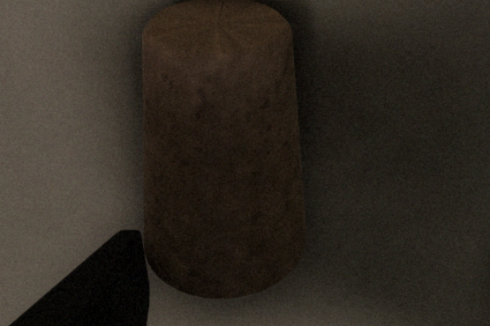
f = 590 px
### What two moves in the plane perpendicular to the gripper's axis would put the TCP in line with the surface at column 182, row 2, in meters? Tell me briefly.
Move 0.019 metres left and 0.040 metres up.

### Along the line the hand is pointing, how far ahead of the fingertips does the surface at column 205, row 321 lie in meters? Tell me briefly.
Looks like 0.013 metres.

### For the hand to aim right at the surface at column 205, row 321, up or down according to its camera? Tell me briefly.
Down from the camera's view.

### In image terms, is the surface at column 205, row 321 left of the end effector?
yep

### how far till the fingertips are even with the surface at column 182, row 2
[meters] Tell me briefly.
About 0.005 metres, forward only.

